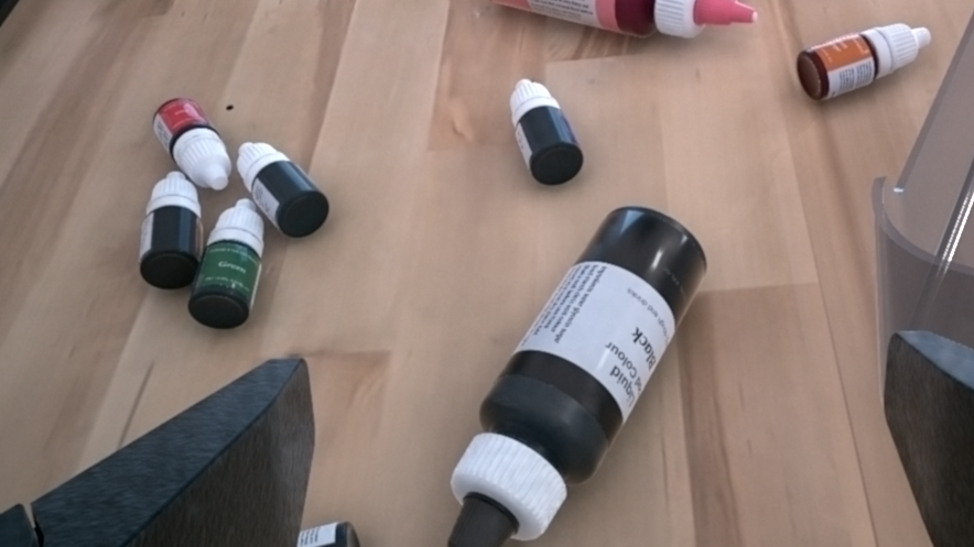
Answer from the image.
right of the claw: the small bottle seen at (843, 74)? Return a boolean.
true
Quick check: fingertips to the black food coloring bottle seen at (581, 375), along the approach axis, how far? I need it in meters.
Approx. 0.139 meters.
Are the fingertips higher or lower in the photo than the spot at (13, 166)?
The fingertips are lower in the photo.
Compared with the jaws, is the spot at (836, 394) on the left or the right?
Right, as far as I can tell.
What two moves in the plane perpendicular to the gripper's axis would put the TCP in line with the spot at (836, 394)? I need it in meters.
The alignment correction needed for the spot at (836, 394) in gripper coordinates is 0.079 meters to the right and 0.090 meters down.
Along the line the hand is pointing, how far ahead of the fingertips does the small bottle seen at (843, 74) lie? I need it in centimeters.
26.1 centimeters or so.
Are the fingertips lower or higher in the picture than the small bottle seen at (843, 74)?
In the picture, the fingertips appear lower than the small bottle seen at (843, 74).
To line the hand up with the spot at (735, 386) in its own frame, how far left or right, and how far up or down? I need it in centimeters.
The sideways and vertical offset from the gripper's axis to the spot at (735, 386) is 5.2 centimeters to the right and 9.1 centimeters down.
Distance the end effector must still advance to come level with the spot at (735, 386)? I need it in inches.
6.4 inches.
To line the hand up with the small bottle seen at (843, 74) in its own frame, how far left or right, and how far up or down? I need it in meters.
It's 0.107 meters to the right and 0.022 meters down in the gripper's frame.
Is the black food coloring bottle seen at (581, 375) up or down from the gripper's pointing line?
It's down.
